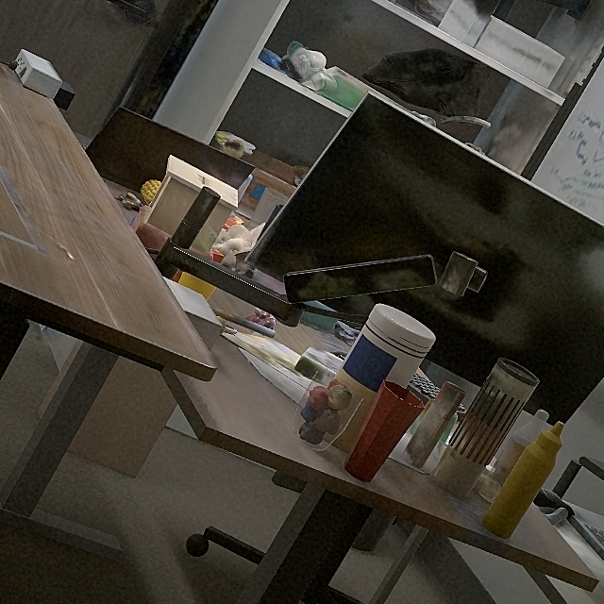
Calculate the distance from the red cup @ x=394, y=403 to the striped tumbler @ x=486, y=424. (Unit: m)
0.27
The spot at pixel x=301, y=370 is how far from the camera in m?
3.43
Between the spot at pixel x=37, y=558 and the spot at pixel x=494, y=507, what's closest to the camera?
spot at pixel x=494, y=507
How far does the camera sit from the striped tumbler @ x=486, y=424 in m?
3.21
